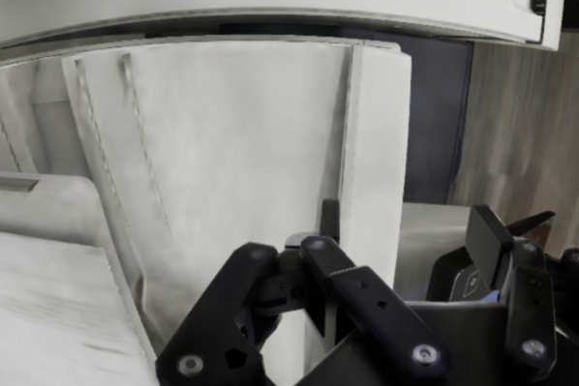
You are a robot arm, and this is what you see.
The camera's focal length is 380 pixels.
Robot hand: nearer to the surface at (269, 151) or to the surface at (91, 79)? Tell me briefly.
The surface at (269, 151) sits closer.
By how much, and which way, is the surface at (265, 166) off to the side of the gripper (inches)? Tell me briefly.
I'd say 2.8 in to the left.
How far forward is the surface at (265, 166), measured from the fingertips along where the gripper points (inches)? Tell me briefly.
Looks like 2.4 in.
